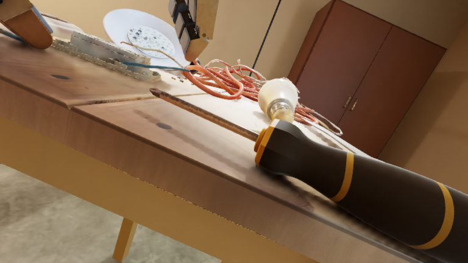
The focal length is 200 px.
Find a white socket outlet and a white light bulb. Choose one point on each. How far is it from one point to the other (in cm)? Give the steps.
White socket outlet: at (104, 52), depth ≈ 19.3 cm
White light bulb: at (281, 103), depth ≈ 24.4 cm
Difference in the image plane ≈ 19.0 cm
Depth difference = 24.4 - 19.3 = 5.1 cm
Straight-line distance = √(difference in the image plane² + depth difference²) = √(19.0² + 5.1²) = 19.7 cm
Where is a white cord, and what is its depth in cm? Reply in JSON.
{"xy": [255, 83], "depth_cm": 46.5}
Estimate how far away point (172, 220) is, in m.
0.130
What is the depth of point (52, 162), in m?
0.131
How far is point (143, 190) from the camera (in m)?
0.127
